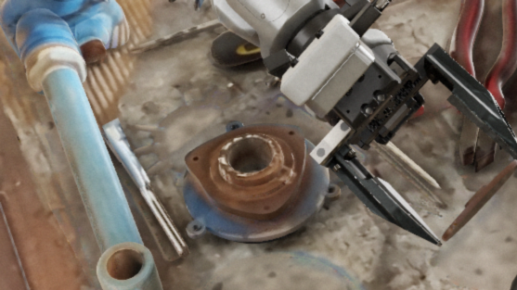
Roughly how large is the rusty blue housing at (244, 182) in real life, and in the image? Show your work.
Actual size ~ 10.9 cm
Edges: (183, 178), (340, 189)
Size in the image = sqrt((340 - 183)**2 + (189 - 178)**2) = 157 px
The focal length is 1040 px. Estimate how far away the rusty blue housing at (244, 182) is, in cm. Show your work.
Distance from the camera = focal length * actual size / size in the image = 1040 * 10.9 / 157 = 72.2 cm
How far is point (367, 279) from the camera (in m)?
0.685
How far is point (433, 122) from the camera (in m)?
0.769
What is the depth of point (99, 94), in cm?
80.5
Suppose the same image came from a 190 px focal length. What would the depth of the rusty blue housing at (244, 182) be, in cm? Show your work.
Distance from the camera = focal length * actual size / size in the image = 190 * 10.9 / 157 = 13.2 cm
